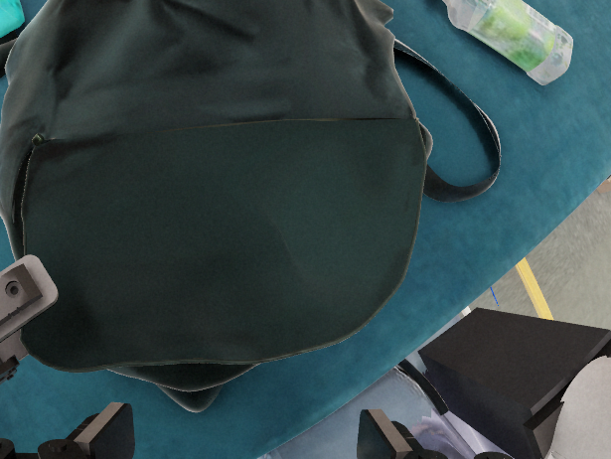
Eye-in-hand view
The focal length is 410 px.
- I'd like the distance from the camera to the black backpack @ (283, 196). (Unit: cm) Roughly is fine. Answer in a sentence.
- The distance from the camera to the black backpack @ (283, 196) is 22 centimetres.
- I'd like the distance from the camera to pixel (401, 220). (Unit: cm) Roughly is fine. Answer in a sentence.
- The distance from the camera to pixel (401, 220) is 22 centimetres.
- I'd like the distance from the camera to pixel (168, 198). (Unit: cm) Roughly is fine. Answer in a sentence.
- The distance from the camera to pixel (168, 198) is 22 centimetres.
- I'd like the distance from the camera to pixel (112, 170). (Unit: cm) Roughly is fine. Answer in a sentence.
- The distance from the camera to pixel (112, 170) is 23 centimetres.
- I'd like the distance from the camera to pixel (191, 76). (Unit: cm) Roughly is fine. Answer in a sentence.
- The distance from the camera to pixel (191, 76) is 26 centimetres.
